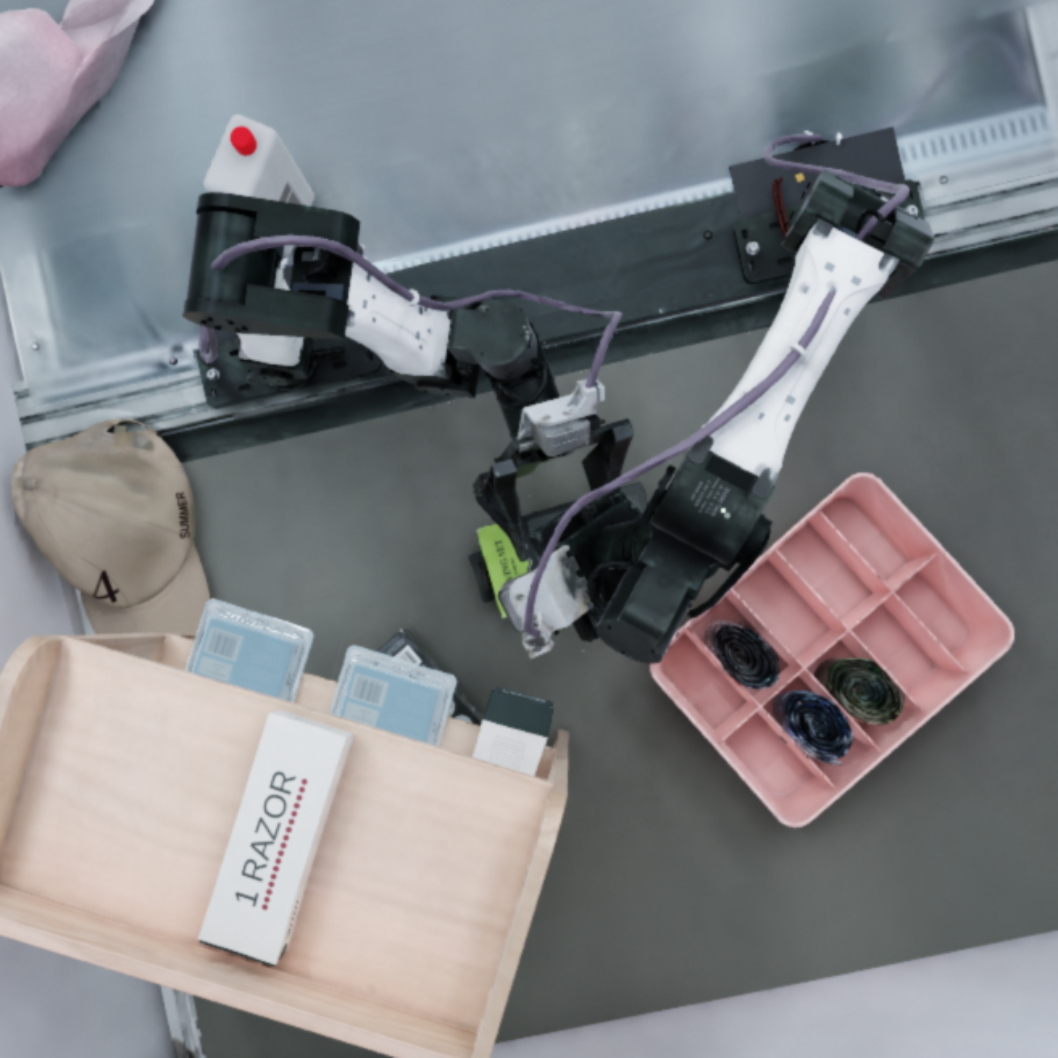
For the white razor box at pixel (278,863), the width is 0.06 meters.
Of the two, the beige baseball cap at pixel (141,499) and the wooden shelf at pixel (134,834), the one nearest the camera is the wooden shelf.
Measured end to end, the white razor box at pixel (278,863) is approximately 0.17 meters.
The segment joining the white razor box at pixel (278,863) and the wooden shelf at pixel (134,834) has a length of 0.12 meters.
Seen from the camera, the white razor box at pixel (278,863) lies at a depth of 0.77 meters.
